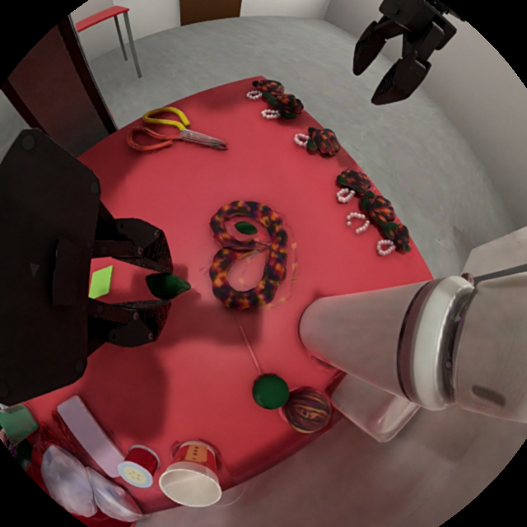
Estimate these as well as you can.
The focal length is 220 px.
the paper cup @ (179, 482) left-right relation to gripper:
left
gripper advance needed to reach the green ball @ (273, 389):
4.5cm
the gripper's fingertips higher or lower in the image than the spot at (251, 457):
higher
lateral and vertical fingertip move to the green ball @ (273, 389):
right: 10.0cm, down: 11.4cm
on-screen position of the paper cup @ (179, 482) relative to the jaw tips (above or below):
below
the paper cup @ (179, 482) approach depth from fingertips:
0.5cm
